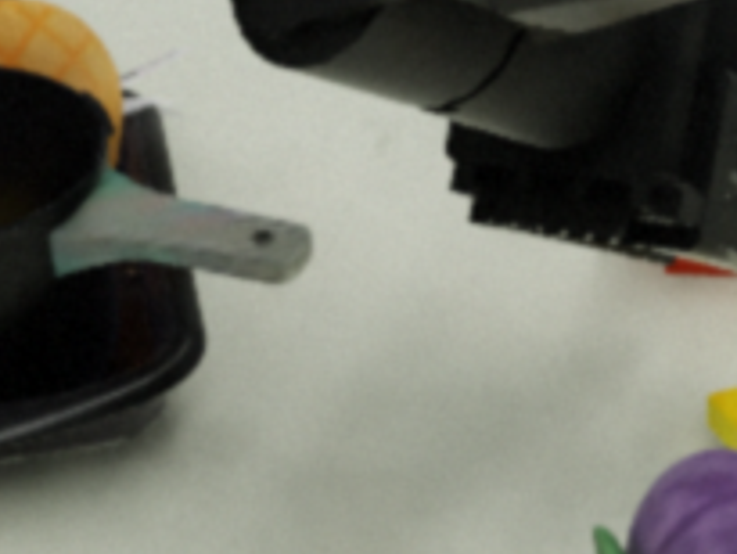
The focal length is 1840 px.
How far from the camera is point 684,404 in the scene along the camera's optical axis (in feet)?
1.932

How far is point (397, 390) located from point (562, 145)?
0.132 m

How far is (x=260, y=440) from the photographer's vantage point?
0.586 metres

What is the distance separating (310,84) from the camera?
81.7 centimetres

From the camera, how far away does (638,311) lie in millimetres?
639

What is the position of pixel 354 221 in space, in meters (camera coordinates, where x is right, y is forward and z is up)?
(-0.005, 0.707, 0.021)

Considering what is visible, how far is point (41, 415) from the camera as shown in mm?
552

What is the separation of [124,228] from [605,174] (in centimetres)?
15.1

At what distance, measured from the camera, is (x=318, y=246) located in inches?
27.23

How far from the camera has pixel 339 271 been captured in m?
0.675

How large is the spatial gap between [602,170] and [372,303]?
6.78 inches

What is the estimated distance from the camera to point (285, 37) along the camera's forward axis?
1.435ft

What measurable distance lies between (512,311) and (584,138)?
0.499 ft

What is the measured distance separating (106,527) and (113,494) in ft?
0.052

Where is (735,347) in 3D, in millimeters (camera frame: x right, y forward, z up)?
(123, 616, -24)

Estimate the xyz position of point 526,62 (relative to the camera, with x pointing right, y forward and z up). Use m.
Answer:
(0.039, 0.459, 0.053)

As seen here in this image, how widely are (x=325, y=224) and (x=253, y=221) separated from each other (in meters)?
0.147

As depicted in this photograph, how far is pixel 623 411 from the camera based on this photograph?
1.927ft
